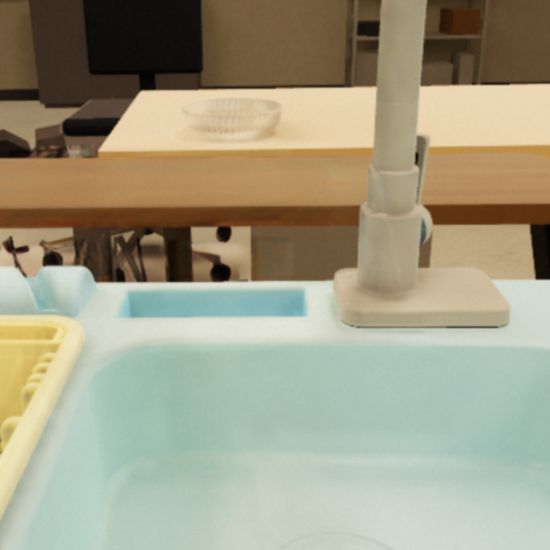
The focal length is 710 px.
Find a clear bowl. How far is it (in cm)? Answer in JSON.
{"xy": [255, 116], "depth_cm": 115.6}
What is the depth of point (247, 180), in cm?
51.6
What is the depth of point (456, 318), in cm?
32.2
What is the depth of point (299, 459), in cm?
32.8
